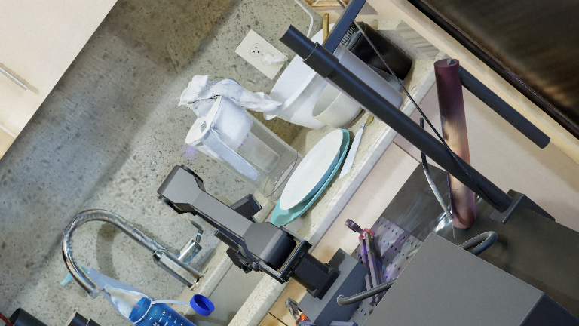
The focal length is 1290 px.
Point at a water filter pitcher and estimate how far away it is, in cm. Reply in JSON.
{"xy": [248, 156], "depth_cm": 302.8}
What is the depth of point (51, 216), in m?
3.207
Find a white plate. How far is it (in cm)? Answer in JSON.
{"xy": [318, 156], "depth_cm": 297.2}
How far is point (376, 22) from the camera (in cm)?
289.6
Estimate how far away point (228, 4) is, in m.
3.256
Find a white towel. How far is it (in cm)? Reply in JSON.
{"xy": [198, 90], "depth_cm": 301.9}
